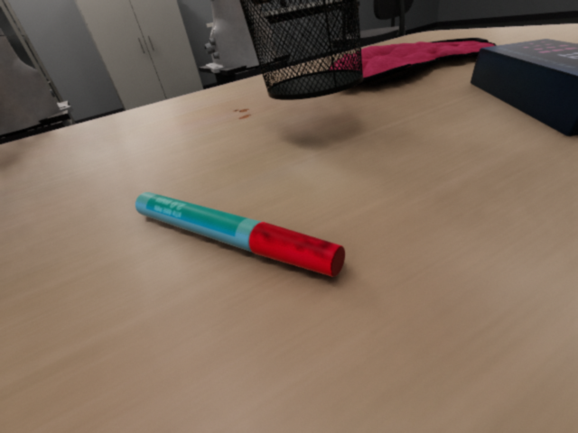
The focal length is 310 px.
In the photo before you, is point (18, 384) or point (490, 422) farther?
point (18, 384)

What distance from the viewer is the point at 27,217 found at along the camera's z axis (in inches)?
9.48

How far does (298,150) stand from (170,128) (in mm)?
213

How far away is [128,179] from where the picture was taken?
0.896 ft

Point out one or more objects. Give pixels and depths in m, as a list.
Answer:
- black mesh pen holder (318, 85): 0.250 m
- pink towel (389, 64): 0.392 m

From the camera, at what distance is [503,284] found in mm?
118

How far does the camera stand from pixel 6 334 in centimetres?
14.0

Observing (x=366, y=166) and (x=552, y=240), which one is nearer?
(x=552, y=240)

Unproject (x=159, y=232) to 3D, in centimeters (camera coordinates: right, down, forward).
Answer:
(-8.0, 1.0, 19.1)

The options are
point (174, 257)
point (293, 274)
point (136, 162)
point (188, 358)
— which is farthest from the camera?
point (136, 162)

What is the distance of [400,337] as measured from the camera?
0.352 feet

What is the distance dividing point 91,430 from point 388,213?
6.04 inches

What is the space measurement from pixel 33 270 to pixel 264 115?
27.0cm

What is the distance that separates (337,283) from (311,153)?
14.4 cm

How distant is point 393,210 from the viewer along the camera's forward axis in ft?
0.56

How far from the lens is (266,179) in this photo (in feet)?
0.74

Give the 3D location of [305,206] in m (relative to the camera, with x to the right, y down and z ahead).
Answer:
(0.010, -0.006, 0.188)

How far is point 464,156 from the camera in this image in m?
0.21
